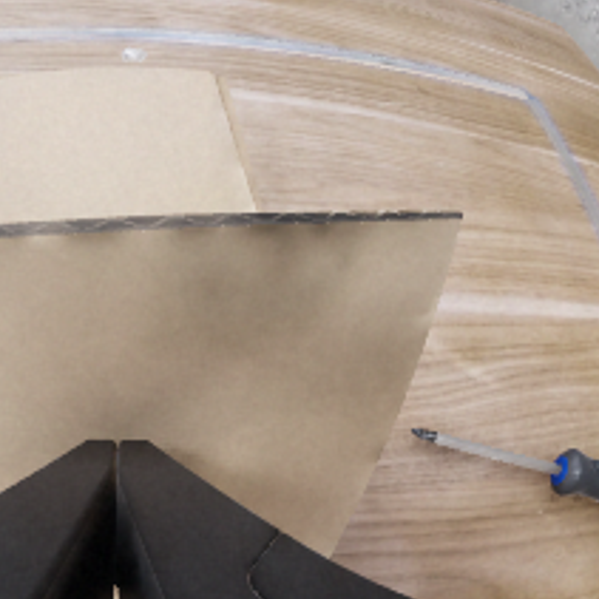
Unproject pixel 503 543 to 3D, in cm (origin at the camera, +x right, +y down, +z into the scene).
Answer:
(12.3, 13.2, 25.7)

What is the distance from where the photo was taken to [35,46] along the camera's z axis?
352 mm

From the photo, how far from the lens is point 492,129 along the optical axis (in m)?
0.450

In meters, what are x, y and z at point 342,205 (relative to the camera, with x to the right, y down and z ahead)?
(0.030, -0.061, 0.341)

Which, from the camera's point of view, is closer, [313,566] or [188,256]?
[313,566]

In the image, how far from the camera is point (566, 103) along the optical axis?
53.7cm

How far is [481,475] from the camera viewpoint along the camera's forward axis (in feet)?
0.896

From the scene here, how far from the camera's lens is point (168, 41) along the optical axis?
39.4 centimetres

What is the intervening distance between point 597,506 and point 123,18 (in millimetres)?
534

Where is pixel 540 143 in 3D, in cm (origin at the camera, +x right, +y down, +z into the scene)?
(24.9, -14.2, 46.6)

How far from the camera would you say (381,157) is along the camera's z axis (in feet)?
1.245

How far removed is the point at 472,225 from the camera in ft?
1.214

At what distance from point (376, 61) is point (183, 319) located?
0.465 meters

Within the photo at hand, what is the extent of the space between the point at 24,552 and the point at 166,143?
0.175 meters

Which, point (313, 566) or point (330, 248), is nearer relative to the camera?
point (313, 566)

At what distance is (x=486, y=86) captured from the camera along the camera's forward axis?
0.493 metres

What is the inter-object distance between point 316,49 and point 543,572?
1.442 ft

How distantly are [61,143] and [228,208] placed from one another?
0.069 m

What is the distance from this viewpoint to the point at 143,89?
0.196m

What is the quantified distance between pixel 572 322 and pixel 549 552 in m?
0.162
